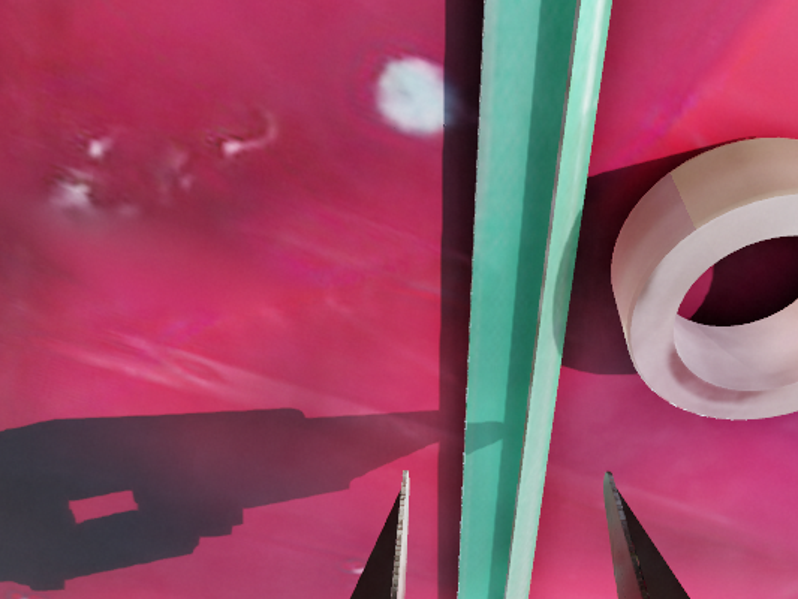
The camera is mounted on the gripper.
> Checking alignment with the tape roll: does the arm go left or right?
right
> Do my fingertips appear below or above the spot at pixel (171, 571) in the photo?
above
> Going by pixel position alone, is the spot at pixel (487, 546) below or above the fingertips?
below
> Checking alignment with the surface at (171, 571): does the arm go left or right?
left
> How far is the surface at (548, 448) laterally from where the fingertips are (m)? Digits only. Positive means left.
-0.009
